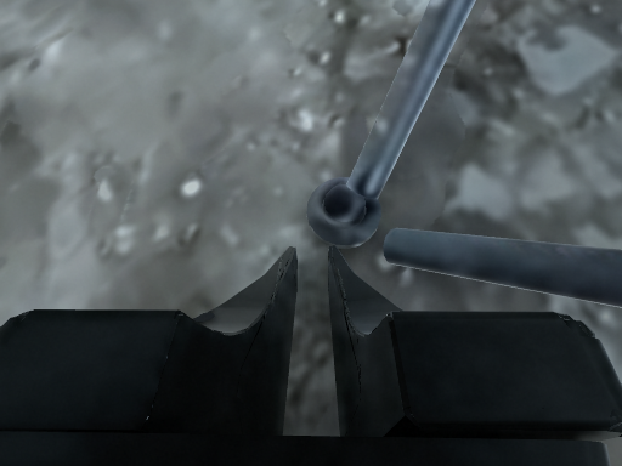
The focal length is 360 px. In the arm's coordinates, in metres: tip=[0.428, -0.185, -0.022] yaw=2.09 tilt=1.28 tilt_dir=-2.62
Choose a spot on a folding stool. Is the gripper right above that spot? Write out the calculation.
Folding stool: at (355, 219)
Where the gripper would land: (313, 256)
Error right in the image ≈ 0.019 m
Error up in the image ≈ 0.012 m
Image right, in the arm's axes = (cos(yaw), sin(yaw)) = (cos(2.09), sin(2.09)) = (-0.496, 0.868)
Image up, in the arm's axes = (-sin(yaw), cos(yaw)) = (-0.868, -0.496)
Move = error right · image right + error up · image up = 0.019 · (-0.496, 0.868) + 0.012 · (-0.868, -0.496) = (-0.020, 0.011) m
Target = tip + move = (0.428, -0.185) + (-0.020, 0.011) = (0.408, -0.174) m
Distance to move = √((-0.020)² + 0.011²) = 0.023 m
Lined up (within 0.02 m)? 0.023 ≥ 0.02, so no
